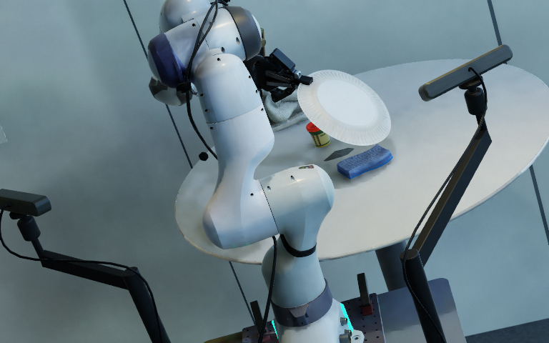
Camera-to-white paper plate at (340, 101) range? Answer in m.
about 2.47 metres

the blue kitchen sponge at (372, 157) further than 1.1 metres from cam
Yes or no?
yes

how far is it the spot at (87, 342) to the blue kitchen sponge at (372, 157)
Answer in m.
about 1.65 metres

Depth of the container at (317, 138) from the viewer? Answer in m.
about 2.70 metres

Is the spot at (10, 68) in excess of 7 metres from the lens? Yes or no?
no

Camera-to-spot at (427, 19) range? Answer in m.
about 3.20 metres

From the camera, how far is the spot at (87, 342)? Answer in m.
about 3.81 metres

Guess how far the spot at (457, 341) is from the lens. Answer in m.
about 2.23 metres

